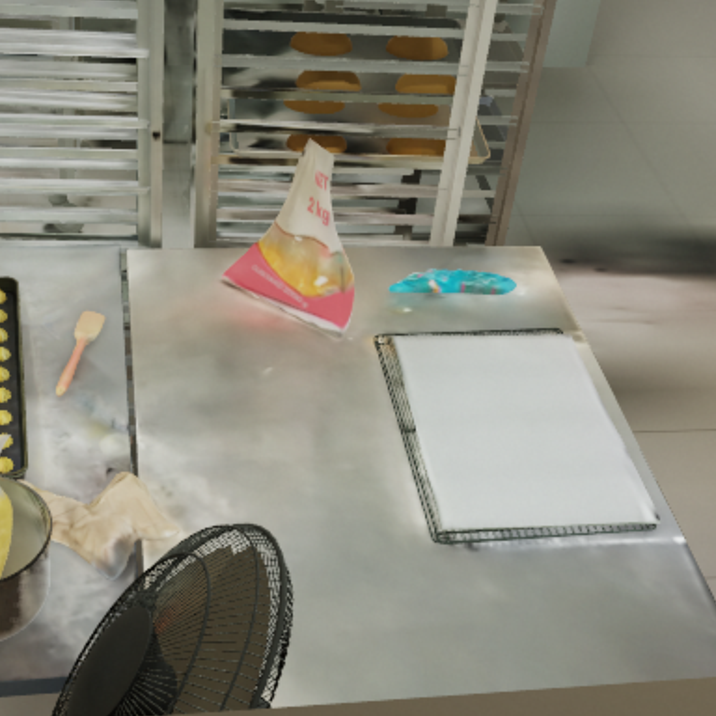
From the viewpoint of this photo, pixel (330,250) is 2.68 metres away.
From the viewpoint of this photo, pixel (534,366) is 2.62 metres away.
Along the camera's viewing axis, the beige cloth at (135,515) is 2.17 metres out.
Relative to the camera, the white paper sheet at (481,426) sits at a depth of 2.46 metres.
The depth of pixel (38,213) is 2.80 metres.
